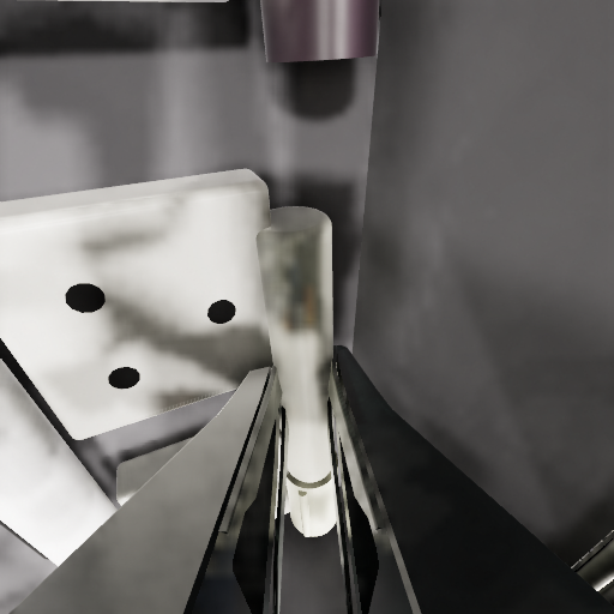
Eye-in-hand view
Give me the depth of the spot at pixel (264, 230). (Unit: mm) Roughly 66 millimetres from the viewpoint.
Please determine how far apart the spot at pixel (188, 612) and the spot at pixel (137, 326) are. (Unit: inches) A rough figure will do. I'd say 2 inches.
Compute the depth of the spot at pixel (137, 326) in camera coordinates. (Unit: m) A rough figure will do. Estimated at 0.07 metres.
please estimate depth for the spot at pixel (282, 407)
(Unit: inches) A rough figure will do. Roughly 4 inches.
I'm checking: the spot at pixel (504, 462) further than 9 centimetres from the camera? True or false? False
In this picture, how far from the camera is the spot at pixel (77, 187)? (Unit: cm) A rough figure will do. The spot at pixel (77, 187) sits about 6 centimetres away.
